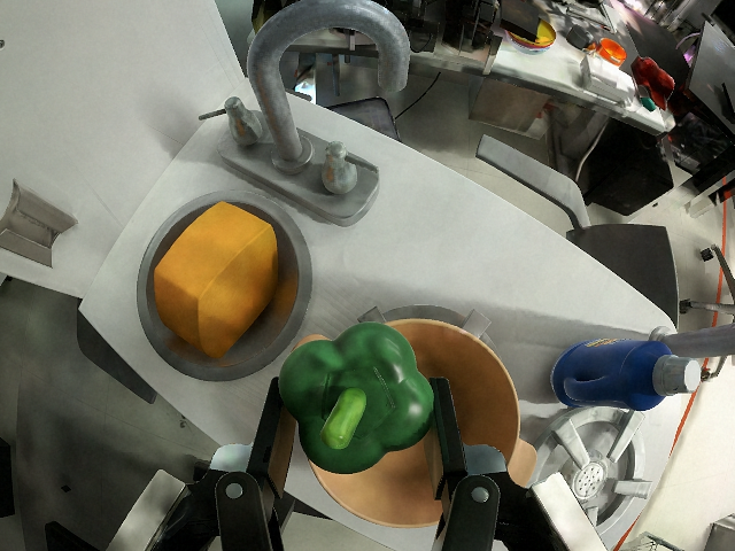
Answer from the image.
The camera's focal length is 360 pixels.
From this vantage point, how far off is the tap knob at (337, 172)? Use a full sentence. Answer: Looking through the camera, the tap knob at (337, 172) is about 24.7 centimeters away.
Next: the green pepper at (369, 387) or point (559, 440), which is closer to the camera? Use a full sentence. Answer: Checking the green pepper at (369, 387) against point (559, 440), the one with less depth is the green pepper at (369, 387).
When you look at this photo, can you tell me which of the two, point (616, 452) or the tap spout at (397, 49), is positioned farther away from the camera that took it? Use a full sentence. Answer: In this photo, of point (616, 452) and the tap spout at (397, 49), the more distant one is point (616, 452).
How far does the blue bottle at (618, 380) lie from the point of view of this shot? Use a full sentence. Answer: The distance between the lens and the blue bottle at (618, 380) is 16.7 centimeters.
How far back from the lens is the large orange block at (194, 274)? Use a full sentence. Answer: The picture puts the large orange block at (194, 274) at a depth of 22.6 centimeters.
